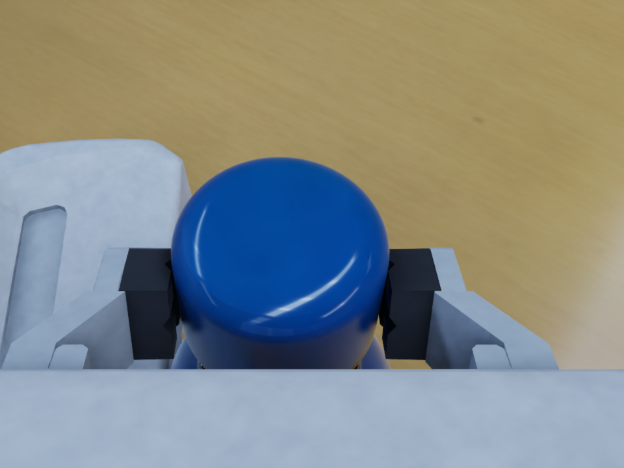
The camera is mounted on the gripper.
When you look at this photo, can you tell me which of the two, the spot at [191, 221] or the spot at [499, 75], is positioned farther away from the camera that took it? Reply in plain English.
The farther one is the spot at [499, 75].
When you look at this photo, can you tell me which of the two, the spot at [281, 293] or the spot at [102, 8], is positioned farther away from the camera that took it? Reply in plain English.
The farther one is the spot at [102, 8].
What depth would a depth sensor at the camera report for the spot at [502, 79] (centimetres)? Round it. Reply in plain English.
Roughly 51 cm.
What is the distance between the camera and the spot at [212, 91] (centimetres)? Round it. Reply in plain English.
It's roughly 50 cm from the lens.
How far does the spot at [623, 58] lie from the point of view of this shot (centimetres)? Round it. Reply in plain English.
Maybe 52 cm.
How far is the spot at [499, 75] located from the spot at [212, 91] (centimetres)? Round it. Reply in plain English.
~17 cm
